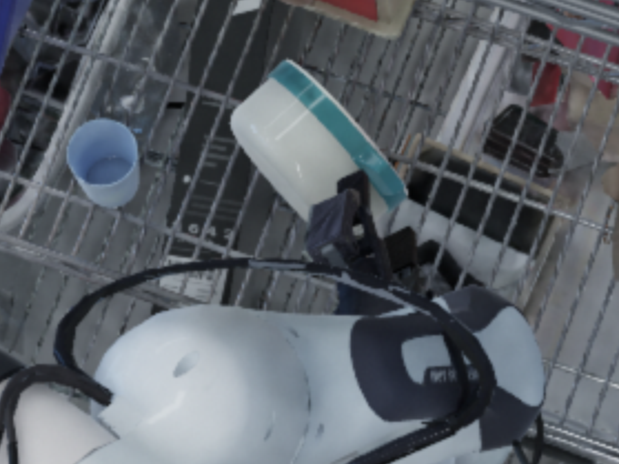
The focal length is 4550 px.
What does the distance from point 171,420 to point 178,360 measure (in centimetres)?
3.2

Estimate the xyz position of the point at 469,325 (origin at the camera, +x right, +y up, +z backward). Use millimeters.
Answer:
(94, -55, -2686)

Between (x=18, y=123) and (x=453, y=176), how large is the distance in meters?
0.641

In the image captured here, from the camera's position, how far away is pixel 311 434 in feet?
8.285

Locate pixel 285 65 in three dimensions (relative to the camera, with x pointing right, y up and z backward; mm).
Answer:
(-17, 113, -3103)

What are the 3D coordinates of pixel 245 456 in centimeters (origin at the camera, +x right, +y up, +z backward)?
(-3.5, -12.1, -245.0)

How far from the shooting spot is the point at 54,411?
2402 mm

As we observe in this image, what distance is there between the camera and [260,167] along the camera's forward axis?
3.144 metres

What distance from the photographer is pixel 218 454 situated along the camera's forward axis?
7.975 feet

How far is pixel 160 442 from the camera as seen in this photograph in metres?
2.421

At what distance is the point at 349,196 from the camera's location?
2.965m

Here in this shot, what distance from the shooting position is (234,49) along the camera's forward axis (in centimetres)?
370.6

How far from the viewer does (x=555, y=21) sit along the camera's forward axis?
2.355 metres

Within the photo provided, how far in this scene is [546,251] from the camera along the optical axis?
3.534 m
